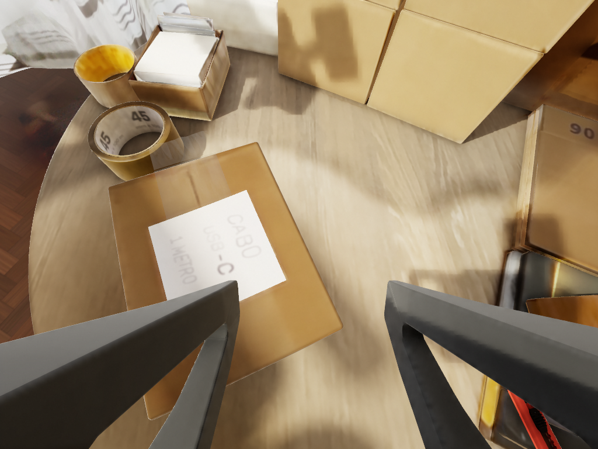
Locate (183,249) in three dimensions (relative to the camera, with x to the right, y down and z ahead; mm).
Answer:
(-72, 16, 165)

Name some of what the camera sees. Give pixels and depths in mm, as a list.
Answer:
- open brown box (205, 96): 345 mm
- flattened box (531, 130): 374 mm

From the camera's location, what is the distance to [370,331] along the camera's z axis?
0.885ft

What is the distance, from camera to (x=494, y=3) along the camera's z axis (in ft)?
0.805

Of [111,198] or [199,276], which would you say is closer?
[199,276]

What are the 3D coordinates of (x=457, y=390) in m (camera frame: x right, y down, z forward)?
(0.151, 0.158, 0.251)

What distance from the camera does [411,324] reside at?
0.222ft

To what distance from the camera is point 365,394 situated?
247 millimetres

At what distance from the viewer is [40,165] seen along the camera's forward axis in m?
1.228

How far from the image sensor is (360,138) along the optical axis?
1.224ft

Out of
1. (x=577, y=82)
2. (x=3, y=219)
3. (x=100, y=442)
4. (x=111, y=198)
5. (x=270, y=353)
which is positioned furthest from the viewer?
(x=3, y=219)

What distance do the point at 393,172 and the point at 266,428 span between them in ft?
1.038

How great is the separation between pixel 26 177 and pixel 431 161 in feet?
5.445

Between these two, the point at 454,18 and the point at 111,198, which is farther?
the point at 454,18

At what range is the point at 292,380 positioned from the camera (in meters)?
0.249

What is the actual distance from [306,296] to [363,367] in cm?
15.0

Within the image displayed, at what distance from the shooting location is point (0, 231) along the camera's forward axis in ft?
3.581

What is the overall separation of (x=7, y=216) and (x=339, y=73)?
4.949ft
